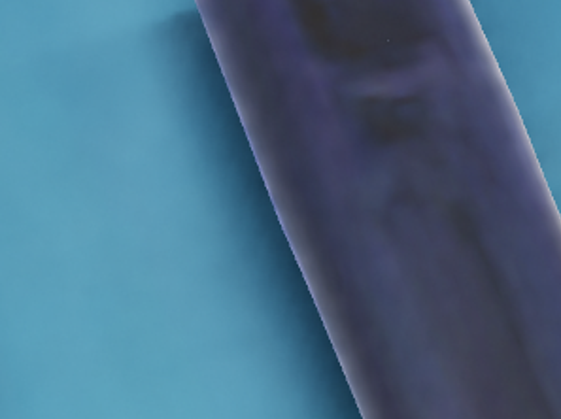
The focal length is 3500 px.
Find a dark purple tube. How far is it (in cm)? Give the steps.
Pixel: (454, 350)
Opposite edges: (292, 252), (534, 151)
Span in pixels = √((534 - 292)² + (252 - 151)²) = 262 px
Real span ≈ 3.2 cm
Distance = focal length · real span / span in pixels = 3500 · 3.2 / 262 = 42.7 cm
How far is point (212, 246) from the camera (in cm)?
45.3
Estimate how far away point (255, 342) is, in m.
0.444
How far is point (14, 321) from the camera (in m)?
0.444
